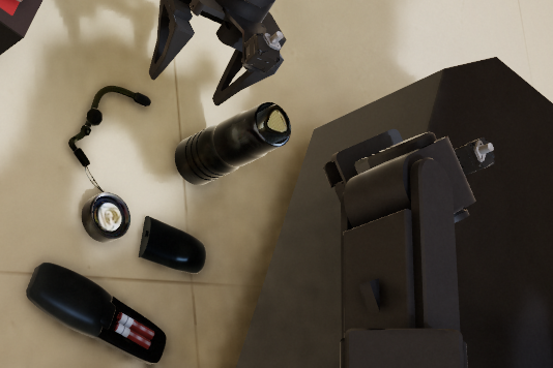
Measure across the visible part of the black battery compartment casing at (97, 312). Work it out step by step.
Real span: about 4.8 cm
Edges: (86, 335), (108, 292)
Span in the image = sqrt((108 - 86)^2 + (335 - 292)^2) = 48 px
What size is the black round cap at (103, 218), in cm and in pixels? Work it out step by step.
Real span: about 5.1 cm
Edges: (84, 228), (127, 206)
Span in the image = sqrt((127 - 84)^2 + (228 - 206)^2) = 48 px
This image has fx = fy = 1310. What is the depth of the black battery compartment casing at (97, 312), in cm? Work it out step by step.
Depth = focal length * real span / span in the image = 1310 * 4.8 / 48 = 131.0 cm
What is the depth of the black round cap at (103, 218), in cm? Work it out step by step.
Depth = focal length * real span / span in the image = 1310 * 5.1 / 48 = 139.2 cm
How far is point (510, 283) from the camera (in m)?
1.292
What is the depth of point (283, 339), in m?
1.286
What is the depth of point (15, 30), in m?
1.240
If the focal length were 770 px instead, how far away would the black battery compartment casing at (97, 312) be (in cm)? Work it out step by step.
Depth = focal length * real span / span in the image = 770 * 4.8 / 48 = 77.0 cm
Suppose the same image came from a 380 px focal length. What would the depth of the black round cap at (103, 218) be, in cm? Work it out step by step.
Depth = focal length * real span / span in the image = 380 * 5.1 / 48 = 40.4 cm
